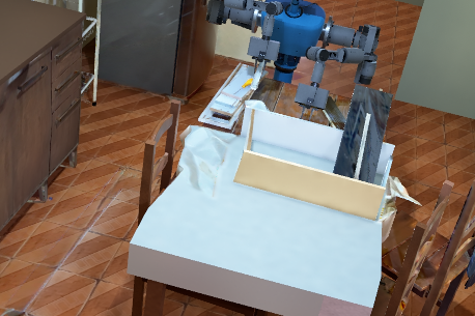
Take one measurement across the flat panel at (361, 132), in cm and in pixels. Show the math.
Physical span: about 16.3 cm
Opposite edges: (344, 128), (383, 139)
Apparent span = sqrt((383 - 344)^2 + (139 - 128)^2) = 41 px
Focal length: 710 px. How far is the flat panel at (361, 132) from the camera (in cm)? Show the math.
Depth = focal length * physical span / apparent span = 710 * 16.3 / 41 = 282.3 cm
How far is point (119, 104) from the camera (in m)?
4.77
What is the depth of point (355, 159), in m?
2.83
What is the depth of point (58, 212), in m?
3.70
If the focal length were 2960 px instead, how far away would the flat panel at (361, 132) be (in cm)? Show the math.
Depth = focal length * physical span / apparent span = 2960 * 16.3 / 41 = 1176.8 cm
